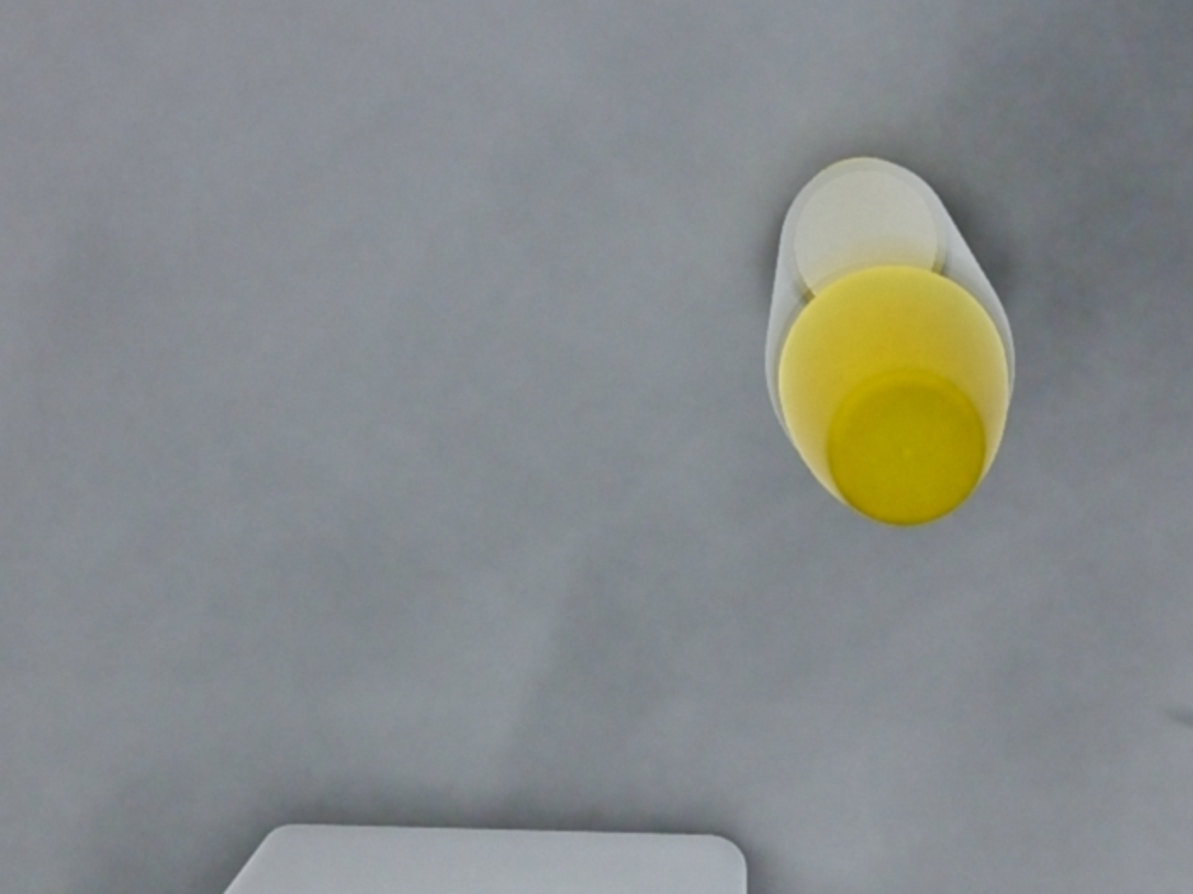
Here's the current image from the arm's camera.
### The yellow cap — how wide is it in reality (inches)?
0.8 inches.

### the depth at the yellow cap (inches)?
5.4 inches.

